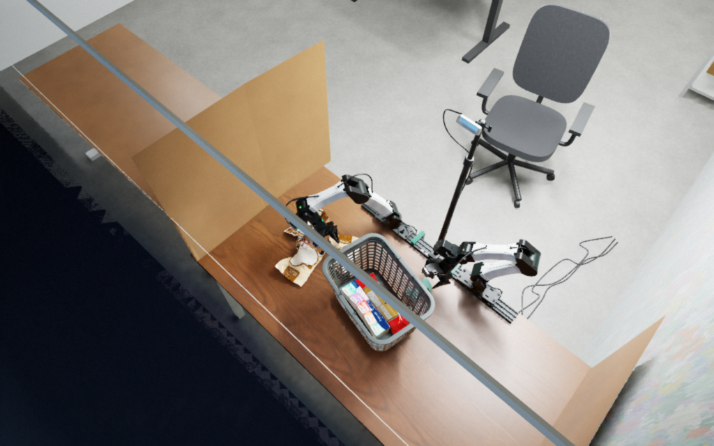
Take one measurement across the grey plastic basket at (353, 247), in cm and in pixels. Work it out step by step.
Physical span ≈ 41.6 cm
Opposite edges: (357, 239), (435, 304)
Span in pixels = sqrt((435 - 357)^2 + (304 - 239)^2) = 102 px
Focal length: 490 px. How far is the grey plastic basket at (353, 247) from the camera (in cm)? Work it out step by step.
Depth = focal length * physical span / span in pixels = 490 * 41.6 / 102 = 199.8 cm
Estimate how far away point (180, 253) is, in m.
3.160
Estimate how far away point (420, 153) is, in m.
3.608
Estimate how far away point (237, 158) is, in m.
2.057
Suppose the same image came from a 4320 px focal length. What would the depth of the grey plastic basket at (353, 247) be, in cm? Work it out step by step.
Depth = focal length * physical span / span in pixels = 4320 * 41.6 / 102 = 1761.9 cm
